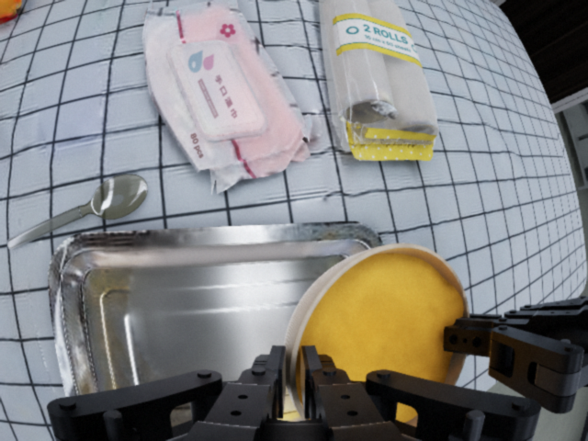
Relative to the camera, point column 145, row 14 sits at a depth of 210 mm.
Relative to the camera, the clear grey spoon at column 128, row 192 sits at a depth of 193 mm.
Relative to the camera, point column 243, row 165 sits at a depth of 216 mm.
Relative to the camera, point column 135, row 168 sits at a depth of 199 mm.
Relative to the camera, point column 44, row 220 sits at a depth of 172 mm.
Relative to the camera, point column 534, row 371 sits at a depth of 82 mm.
